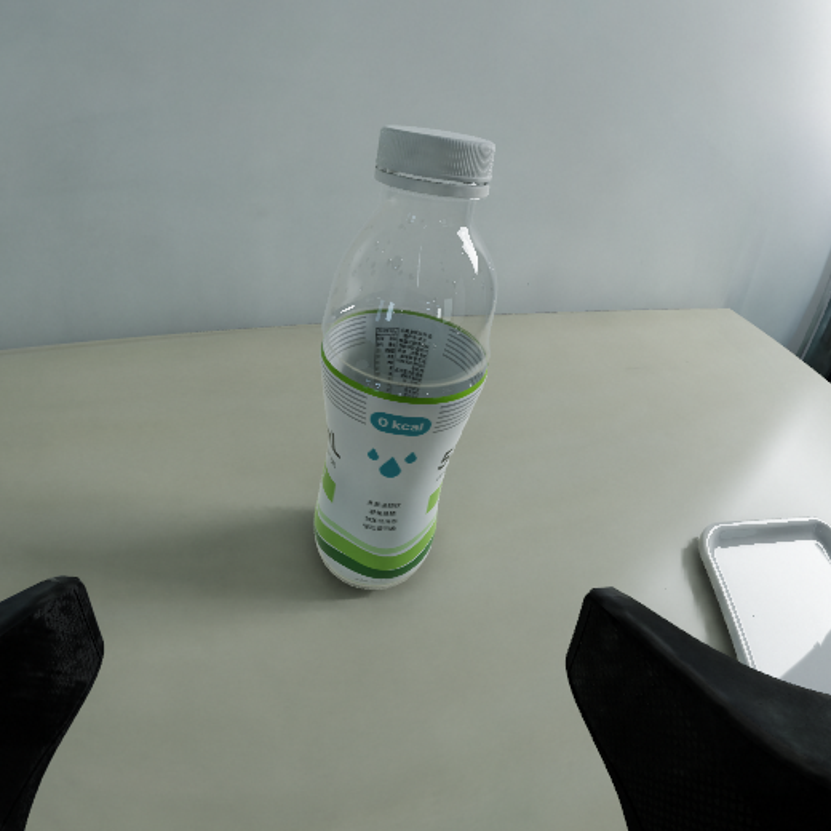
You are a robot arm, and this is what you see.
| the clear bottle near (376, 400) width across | 6.1 cm |
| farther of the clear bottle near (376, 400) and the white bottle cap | The clear bottle |
